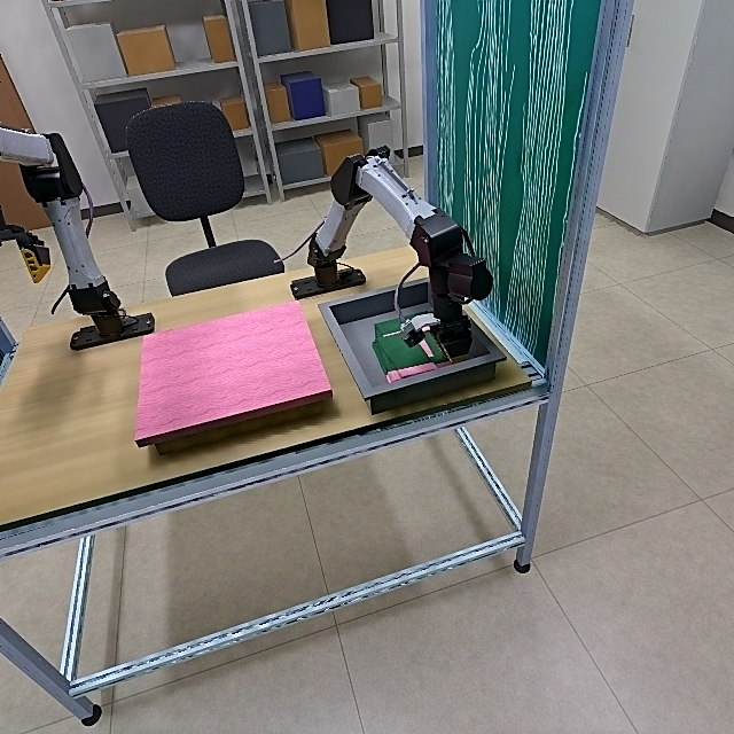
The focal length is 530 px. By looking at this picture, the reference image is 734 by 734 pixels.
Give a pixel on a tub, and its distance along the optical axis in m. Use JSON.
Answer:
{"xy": [361, 309], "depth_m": 1.269}

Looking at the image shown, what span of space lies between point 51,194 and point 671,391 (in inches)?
83.99

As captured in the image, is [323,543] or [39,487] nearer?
[39,487]

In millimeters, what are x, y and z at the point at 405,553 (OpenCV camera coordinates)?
(118, 572, 1621)

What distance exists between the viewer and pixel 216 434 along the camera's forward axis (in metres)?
1.002

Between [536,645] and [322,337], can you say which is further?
[536,645]

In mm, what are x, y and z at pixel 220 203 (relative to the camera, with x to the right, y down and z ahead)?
(-626, -700, 2261)

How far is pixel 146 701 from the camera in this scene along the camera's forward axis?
136.0 centimetres

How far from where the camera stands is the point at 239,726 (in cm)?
129.6

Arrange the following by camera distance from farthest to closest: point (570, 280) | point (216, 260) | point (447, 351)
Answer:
1. point (216, 260)
2. point (447, 351)
3. point (570, 280)

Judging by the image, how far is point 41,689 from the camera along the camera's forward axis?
1.405 meters

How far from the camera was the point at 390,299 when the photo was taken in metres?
1.280

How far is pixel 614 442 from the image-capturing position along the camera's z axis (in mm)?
1889

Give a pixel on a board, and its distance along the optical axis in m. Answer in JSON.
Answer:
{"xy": [258, 349], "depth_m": 1.114}

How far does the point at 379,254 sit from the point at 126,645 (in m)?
1.320

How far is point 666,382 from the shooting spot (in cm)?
210.2

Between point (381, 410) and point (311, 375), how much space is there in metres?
0.152

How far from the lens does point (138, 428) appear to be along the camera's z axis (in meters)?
0.956

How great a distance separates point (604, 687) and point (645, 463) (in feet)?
2.544
